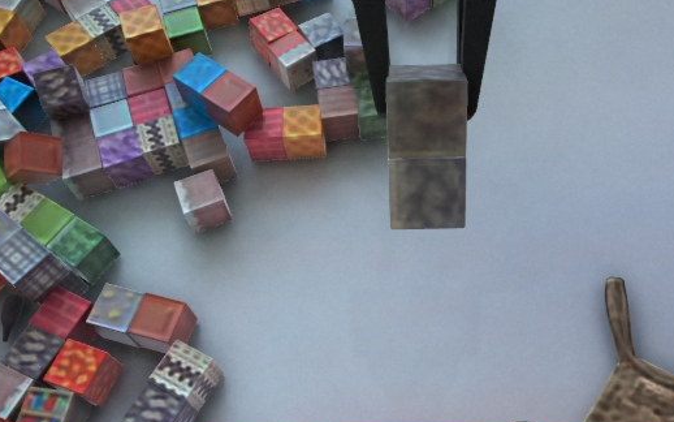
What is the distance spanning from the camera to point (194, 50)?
418 millimetres

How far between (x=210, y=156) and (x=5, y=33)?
0.16 m

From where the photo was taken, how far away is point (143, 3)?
0.42 metres

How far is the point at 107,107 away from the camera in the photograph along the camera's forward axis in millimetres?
385

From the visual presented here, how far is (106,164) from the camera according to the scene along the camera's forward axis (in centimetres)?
36.6

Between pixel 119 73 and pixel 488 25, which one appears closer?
pixel 488 25

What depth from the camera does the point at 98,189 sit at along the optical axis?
1.240 ft

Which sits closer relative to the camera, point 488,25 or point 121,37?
point 488,25

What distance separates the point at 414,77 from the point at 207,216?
0.666 ft

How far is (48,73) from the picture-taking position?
371 millimetres

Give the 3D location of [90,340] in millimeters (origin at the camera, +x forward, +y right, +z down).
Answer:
(338, -114, 61)

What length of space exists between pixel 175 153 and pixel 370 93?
107 millimetres

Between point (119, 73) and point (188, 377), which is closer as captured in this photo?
point (188, 377)

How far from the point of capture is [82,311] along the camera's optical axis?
0.33m

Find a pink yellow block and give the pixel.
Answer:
[283, 132]

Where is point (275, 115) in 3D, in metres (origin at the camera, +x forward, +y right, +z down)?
(0.372, -0.032, -0.050)

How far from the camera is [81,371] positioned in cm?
31.1

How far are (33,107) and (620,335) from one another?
0.33 m
